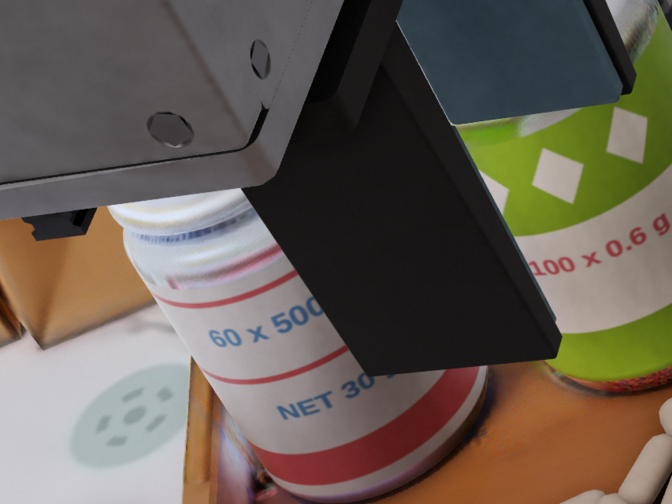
Guess how far the surface at <465, 331> is from the lens. Answer in m.
Answer: 0.422 meters
Between the surface at <520, 444> and the surface at <490, 84>, which is at greater depth?
Answer: The surface at <520, 444>
How far are the surface at <429, 379> and the surface at <410, 379> from each other? Answer in m.
Answer: 0.005 meters
What's the depth of the surface at <330, 70> in this frame? Answer in m.
Answer: 0.367 meters
Calculate the distance from the surface at <666, 83> to the surface at <490, 84>. Answer in m.
Answer: 0.124 meters
Let me know the depth of the surface at <666, 83>. Answer in m.
Answer: 0.576 meters
Camera distance of the surface at <410, 379>? Answer in m.
Answer: 0.606 meters
